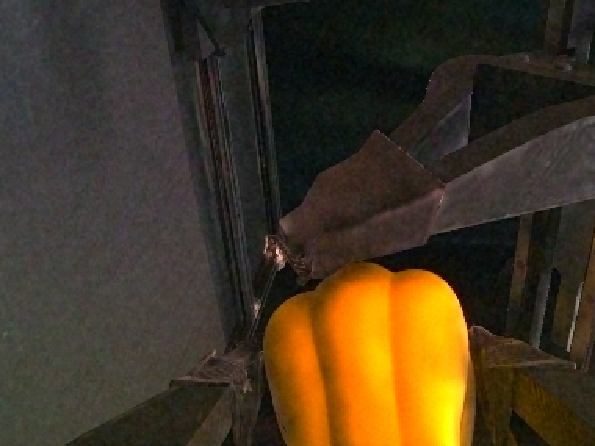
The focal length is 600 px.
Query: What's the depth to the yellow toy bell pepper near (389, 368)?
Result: ~5 inches.
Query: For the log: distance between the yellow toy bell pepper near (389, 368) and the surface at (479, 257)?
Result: ~28 inches.
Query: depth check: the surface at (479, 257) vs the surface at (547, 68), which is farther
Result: The surface at (479, 257).
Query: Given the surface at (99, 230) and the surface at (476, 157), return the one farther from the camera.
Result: The surface at (99, 230).
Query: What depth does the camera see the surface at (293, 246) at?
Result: ~5 inches.
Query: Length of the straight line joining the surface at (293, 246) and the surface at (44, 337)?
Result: ~11 inches.
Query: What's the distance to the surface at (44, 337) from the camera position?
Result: ~13 inches.
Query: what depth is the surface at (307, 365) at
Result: ~5 inches.
